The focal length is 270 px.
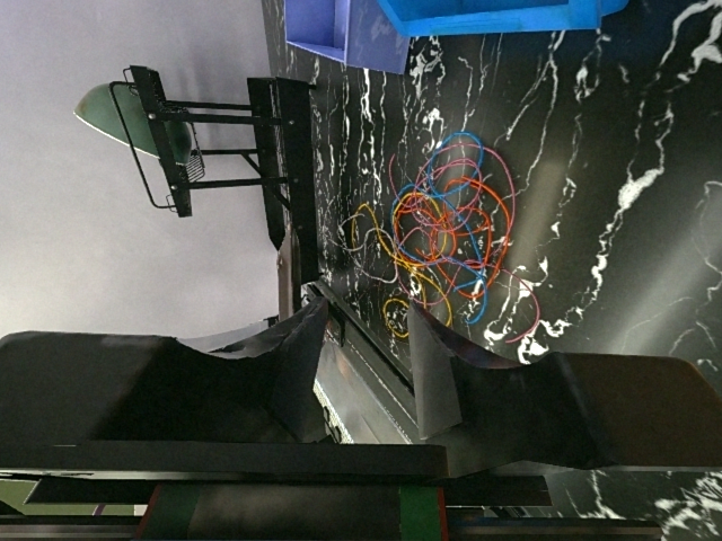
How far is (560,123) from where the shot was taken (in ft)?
0.61

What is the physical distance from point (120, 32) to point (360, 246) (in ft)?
1.99

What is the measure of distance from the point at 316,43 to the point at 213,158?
45.7 cm

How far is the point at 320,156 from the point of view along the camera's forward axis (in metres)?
0.53

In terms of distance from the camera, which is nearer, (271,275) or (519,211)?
(519,211)

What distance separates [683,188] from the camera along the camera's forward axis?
14.2 cm

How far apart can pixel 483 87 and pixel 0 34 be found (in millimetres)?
770

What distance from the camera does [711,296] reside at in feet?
0.47

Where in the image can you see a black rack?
(297, 171)

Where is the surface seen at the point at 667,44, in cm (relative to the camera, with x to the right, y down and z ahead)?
(17.1, -12.6, 13.4)

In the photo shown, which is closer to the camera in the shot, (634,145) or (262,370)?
(262,370)

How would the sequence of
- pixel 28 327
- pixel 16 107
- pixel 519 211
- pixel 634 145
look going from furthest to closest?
1. pixel 28 327
2. pixel 16 107
3. pixel 519 211
4. pixel 634 145

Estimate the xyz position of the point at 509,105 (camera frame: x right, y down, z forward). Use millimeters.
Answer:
(125, -138, 213)

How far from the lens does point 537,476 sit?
0.214 ft

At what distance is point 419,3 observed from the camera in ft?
0.67

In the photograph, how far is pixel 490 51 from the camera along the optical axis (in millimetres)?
215

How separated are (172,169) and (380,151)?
31.8cm

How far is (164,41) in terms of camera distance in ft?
1.90
